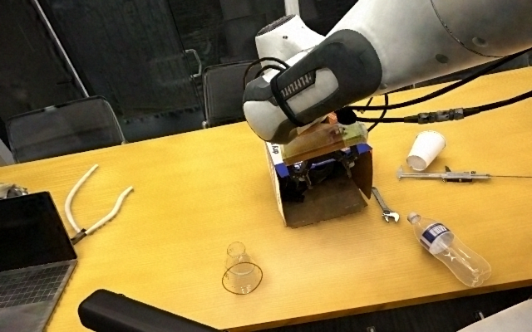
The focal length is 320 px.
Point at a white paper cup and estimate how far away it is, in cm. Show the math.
Position in the image: (428, 144)
Edge pixels: (408, 165), (438, 133)
Span in pixels = sqrt((438 - 408)^2 + (165 - 133)^2) = 44 px
Physical span: about 13.1 cm
Distance from the camera = focal length * physical span / span in pixels = 320 * 13.1 / 44 = 95.3 cm
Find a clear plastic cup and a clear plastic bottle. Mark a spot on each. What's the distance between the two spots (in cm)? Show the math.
Clear plastic cup: pixel (243, 266), depth: about 80.1 cm
Clear plastic bottle: pixel (442, 241), depth: about 68.7 cm
Difference across the image: about 44.2 cm
Depth difference = 80.1 - 68.7 = 11.4 cm
Straight-line distance = sqrt(difference across the image^2 + depth difference^2) = sqrt(44.2^2 + 11.4^2) = 45.6 cm
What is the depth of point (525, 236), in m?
0.731
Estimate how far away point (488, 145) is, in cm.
100.3
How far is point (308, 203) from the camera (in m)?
0.927
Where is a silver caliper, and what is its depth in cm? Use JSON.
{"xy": [463, 177], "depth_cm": 89.2}
